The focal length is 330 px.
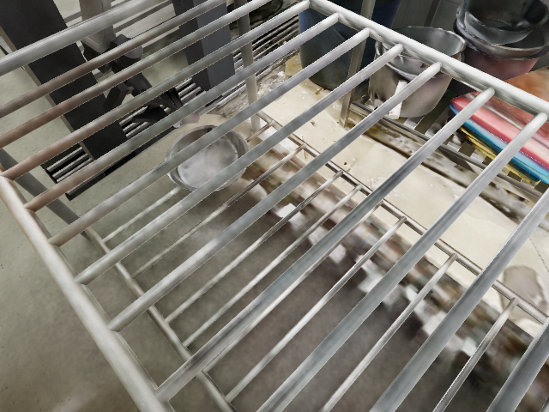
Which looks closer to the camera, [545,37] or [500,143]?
[500,143]

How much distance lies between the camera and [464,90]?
116.3cm

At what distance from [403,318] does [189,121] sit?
76.6 centimetres

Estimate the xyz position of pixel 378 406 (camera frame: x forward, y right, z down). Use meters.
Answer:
(0.329, 0.103, 0.197)

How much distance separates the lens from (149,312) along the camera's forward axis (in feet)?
2.733

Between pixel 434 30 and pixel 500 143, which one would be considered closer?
pixel 500 143

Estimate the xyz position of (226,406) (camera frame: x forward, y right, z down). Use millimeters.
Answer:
(721, -103, 433)

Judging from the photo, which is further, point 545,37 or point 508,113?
point 545,37

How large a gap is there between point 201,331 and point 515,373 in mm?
646

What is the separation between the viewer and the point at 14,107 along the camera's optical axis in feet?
1.915

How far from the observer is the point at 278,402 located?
0.332m

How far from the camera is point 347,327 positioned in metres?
0.366

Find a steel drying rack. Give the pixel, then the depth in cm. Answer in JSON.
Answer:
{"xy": [238, 329], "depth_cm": 37.1}

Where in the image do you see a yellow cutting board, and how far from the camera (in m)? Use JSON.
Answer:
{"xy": [470, 132], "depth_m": 1.019}

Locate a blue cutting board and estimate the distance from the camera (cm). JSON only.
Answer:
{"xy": [501, 142], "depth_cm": 95.0}

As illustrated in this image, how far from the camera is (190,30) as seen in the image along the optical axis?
126.0 cm

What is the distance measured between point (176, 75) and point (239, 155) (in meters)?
0.499

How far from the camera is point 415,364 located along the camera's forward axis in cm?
34.5

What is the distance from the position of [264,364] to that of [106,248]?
534mm

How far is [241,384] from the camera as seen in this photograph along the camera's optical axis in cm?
74.5
